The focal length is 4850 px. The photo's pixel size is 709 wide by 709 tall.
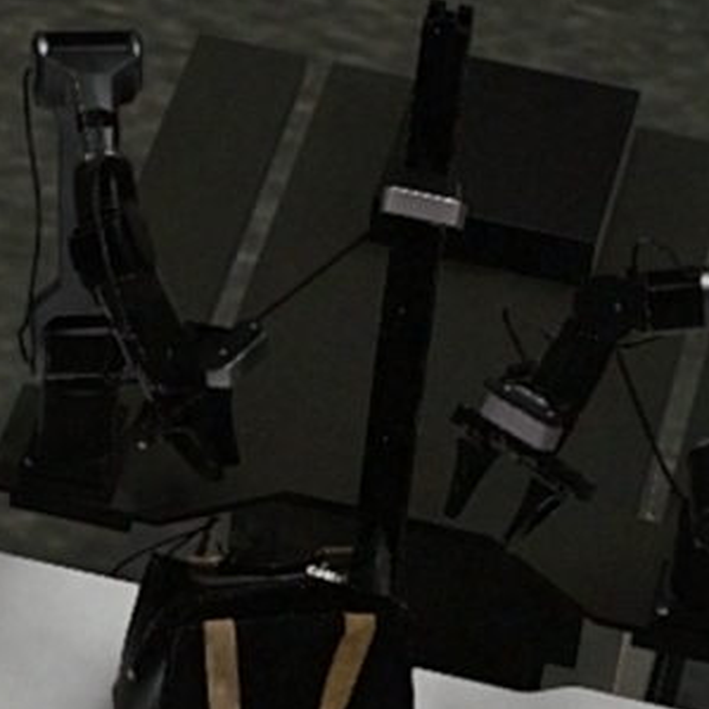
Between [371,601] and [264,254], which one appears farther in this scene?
[264,254]

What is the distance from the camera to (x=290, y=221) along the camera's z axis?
16.173ft

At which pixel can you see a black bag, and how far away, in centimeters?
[226,672], 424.0 centimeters

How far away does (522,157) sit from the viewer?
16.211 ft

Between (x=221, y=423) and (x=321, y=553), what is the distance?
161 mm

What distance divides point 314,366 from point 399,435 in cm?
29.8

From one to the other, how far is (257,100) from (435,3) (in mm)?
887

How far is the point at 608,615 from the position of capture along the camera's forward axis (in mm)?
4525

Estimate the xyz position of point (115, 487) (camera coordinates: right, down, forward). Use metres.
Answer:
(-0.226, 0.125, 4.573)

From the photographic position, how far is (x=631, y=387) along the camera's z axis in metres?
4.781

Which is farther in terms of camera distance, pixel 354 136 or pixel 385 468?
pixel 354 136

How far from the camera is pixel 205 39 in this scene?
5141 millimetres

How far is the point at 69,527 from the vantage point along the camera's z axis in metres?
5.644

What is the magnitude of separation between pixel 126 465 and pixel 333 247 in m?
0.407

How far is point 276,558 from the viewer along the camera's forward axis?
16.295ft

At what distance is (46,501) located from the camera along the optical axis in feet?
15.047

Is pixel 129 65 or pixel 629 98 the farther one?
pixel 629 98

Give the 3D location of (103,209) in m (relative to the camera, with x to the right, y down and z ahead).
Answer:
(-0.217, -0.125, 4.186)
